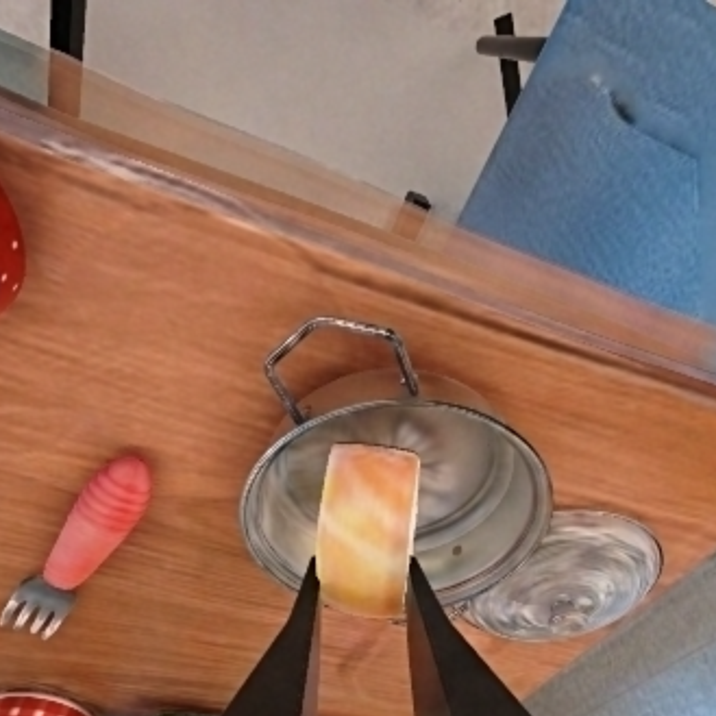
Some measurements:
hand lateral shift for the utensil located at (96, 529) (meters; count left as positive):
0.098
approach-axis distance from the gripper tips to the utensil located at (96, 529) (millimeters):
31
